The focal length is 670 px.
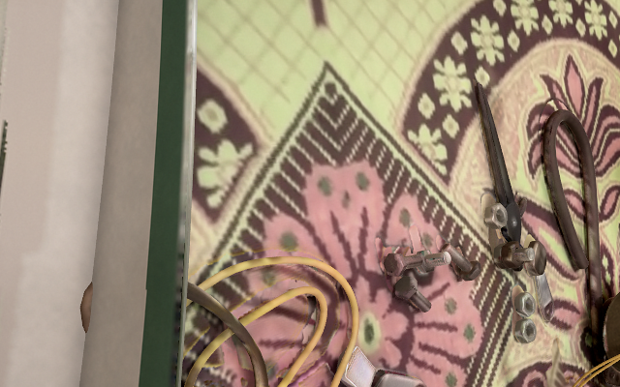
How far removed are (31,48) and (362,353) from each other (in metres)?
0.179

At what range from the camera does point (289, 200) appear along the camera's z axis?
287mm

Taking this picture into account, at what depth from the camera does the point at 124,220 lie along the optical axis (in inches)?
8.58

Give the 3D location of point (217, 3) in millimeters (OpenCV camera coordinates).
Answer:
(-38, -79, 277)

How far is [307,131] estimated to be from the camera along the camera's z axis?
0.979 feet

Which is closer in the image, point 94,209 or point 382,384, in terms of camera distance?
point 94,209

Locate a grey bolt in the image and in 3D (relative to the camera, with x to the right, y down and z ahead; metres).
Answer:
(395, 264), at (0.040, 0.033, 0.310)

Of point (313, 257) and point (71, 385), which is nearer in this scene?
point (71, 385)

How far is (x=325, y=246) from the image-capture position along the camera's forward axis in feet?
0.972

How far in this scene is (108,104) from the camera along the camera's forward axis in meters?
0.237

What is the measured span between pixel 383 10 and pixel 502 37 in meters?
0.100

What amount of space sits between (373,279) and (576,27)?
0.264 metres

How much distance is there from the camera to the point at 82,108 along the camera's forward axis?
0.757 ft

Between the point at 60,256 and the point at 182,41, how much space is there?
0.081m

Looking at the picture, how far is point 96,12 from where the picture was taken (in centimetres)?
23.8

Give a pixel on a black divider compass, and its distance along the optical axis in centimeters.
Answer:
[498, 163], 37.8 centimeters

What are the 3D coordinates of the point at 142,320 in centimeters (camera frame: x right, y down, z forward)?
(-5.0, 3.8, 20.2)

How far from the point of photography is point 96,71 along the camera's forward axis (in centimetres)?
23.5
